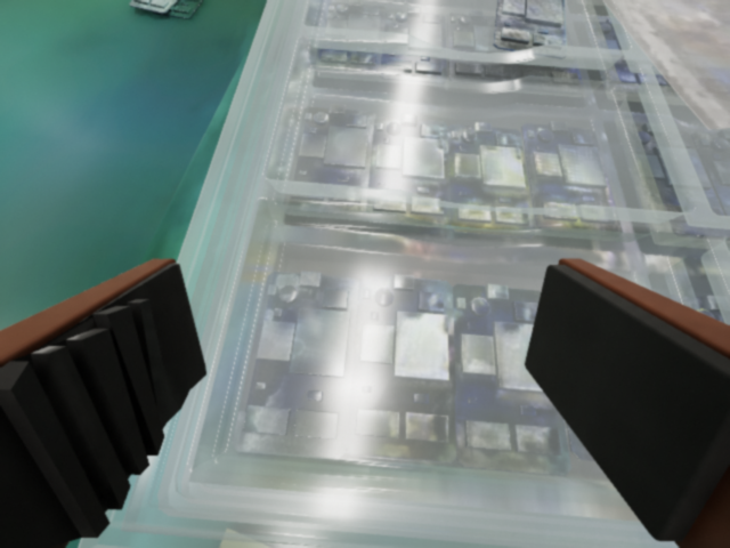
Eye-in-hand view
Moving straight along its axis, the tool tip reaches the level of the circuit board at (178, 10) after 0.278 m.
The TCP reaches point (143, 184) after a tool-frame translation of 0.143 m left, 0.012 m up and 0.153 m forward.
Before approaching the circuit board at (178, 10), the arm must first move 0.159 m left and 0.144 m up.
Relative to where the gripper currently aims, point (81, 81) lies 0.213 m left and 0.081 m up.
The up/down offset of point (38, 167) from the tool axis, in the tool frame, is 0.023 m up.
The left/right displacement of point (38, 167) relative to the tool tip is 0.214 m left.
The remaining forward travel before the fingers are even with point (38, 167) is 0.161 m.
